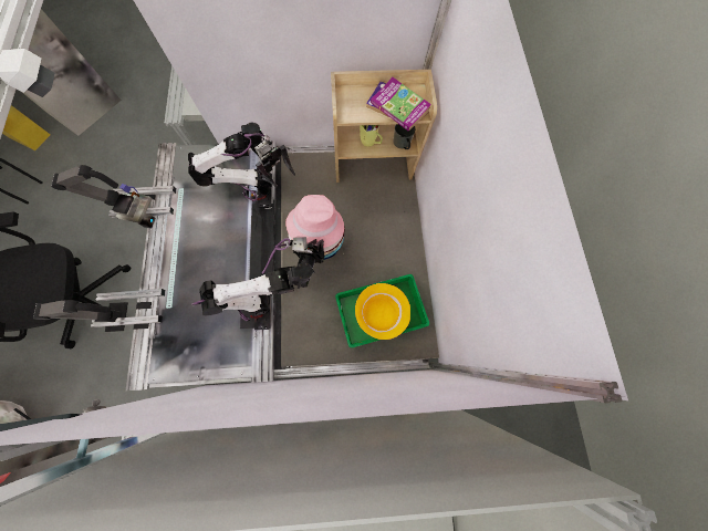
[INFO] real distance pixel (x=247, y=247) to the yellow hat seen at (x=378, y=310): 71.2 cm
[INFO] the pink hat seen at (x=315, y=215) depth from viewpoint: 115.7 cm
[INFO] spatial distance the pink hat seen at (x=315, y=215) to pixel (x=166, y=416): 77.3 cm
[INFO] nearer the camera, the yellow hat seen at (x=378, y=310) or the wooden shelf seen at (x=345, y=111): The wooden shelf
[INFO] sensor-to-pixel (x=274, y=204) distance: 158.2 cm
